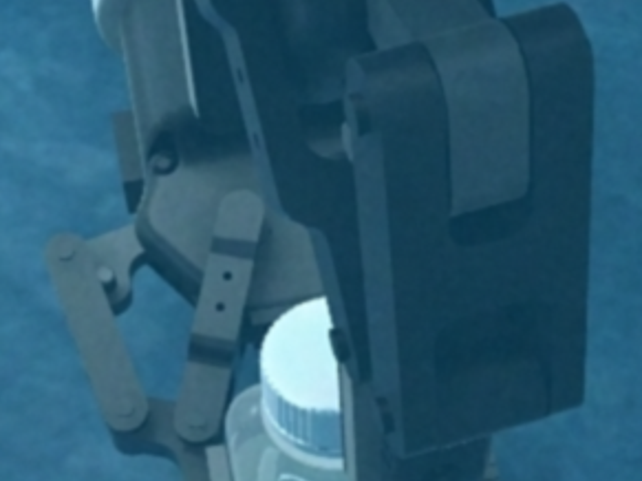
**Question:** Which is farther away in this picture, the spot at pixel (501,453) or the spot at pixel (1,71)?
**Answer:** The spot at pixel (1,71) lies farther out.

**Question:** I'd like the distance from the camera to the spot at pixel (334,435). Use mm.
**Answer:** Approximately 375 millimetres.

**Question:** Where along the depth axis is the spot at pixel (186,120), counting from the camera in mm?
**Answer:** Close to 451 millimetres.

**Question:** Okay, the spot at pixel (640,431) versus the spot at pixel (153,25): which one's closer to the camera?
**Answer:** The spot at pixel (153,25) is nearer the lens.

**Question:** Depth of the spot at pixel (162,71) from the viewer in mm?
**Answer:** Around 458 millimetres.

